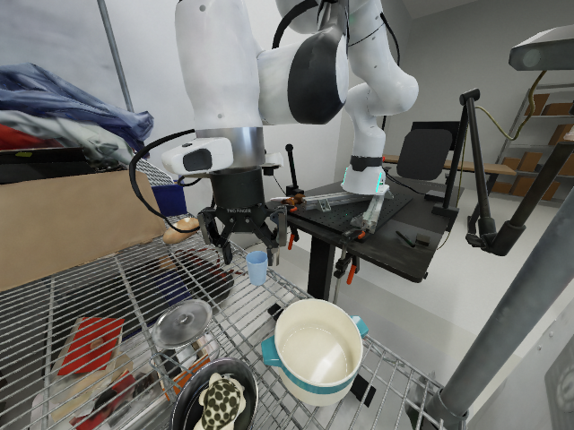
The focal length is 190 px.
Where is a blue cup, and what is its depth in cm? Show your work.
Location: (252, 259)
Endpoints: (256, 250), (256, 285)
Apparent span = 285 - 250 = 35 px
Physical span ≈ 7.8 cm
Depth = focal length * physical span / apparent span = 190 * 7.8 / 35 = 42.3 cm
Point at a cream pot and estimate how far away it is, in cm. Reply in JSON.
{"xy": [327, 354], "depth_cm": 30.3}
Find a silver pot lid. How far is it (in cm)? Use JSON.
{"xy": [190, 319], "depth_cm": 35.2}
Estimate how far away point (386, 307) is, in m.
1.262
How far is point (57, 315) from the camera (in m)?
0.772
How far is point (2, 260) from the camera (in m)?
0.404
